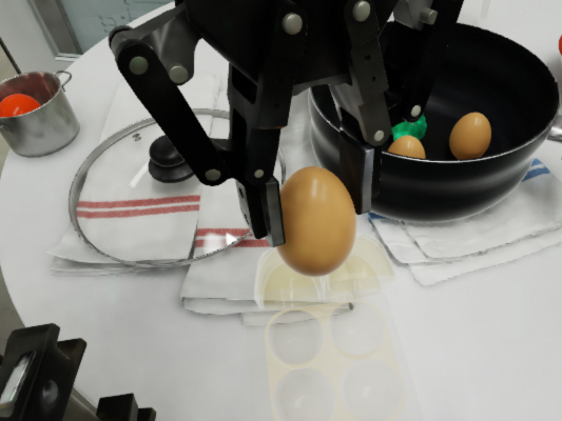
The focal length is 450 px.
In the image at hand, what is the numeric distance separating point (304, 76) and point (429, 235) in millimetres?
320

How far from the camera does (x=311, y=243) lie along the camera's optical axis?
0.668 ft

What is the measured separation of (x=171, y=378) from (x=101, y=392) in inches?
2.29

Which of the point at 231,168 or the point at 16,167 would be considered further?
the point at 16,167

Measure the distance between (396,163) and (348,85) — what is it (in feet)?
0.727

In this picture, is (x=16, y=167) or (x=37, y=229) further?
(x=16, y=167)

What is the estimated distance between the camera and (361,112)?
0.183 metres

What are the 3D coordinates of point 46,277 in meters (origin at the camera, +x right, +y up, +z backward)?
(-0.236, -0.067, -0.461)

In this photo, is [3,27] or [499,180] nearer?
[499,180]

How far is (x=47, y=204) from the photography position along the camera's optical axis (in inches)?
20.76

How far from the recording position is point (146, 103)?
5.74 inches

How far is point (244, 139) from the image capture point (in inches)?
7.47

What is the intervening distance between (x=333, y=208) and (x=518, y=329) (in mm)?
279

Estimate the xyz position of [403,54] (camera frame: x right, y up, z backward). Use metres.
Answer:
(0.052, 0.066, -0.190)

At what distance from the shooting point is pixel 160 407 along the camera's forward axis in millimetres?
369

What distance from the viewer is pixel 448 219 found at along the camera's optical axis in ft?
1.432

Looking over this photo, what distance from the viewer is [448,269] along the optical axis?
425mm

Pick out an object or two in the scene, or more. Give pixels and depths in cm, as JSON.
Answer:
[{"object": "small silver pot", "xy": [53, 123], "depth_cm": 56.1}, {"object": "egg", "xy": [322, 237], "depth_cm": 20.2}]
